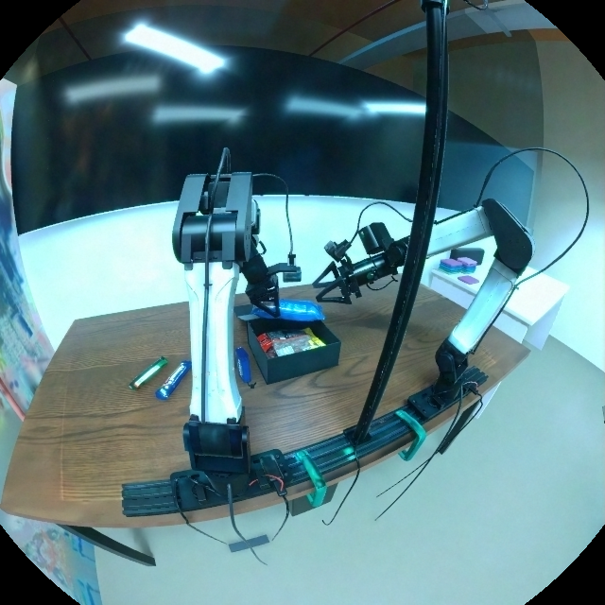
> please estimate depth for the point at (191,318)
I need it in m.
0.283 m or so.
> Depth reading at the black container box at (321,359) in m?
0.633 m from the camera.
> Measure how far the black container box at (321,359) and the dark blue chocolate bar at (180,371) are from each other. I need it in m.
My estimate is 0.361 m.
> Could you estimate how far the dark blue chocolate bar at (180,371) is from the camera in m?
Maybe 0.584 m.
> What depth does the camera see the point at (529,321) at in m?
0.928 m, roughly.
> What's the range from the camera to the point at (369,309) in m?
0.964 m from the camera.
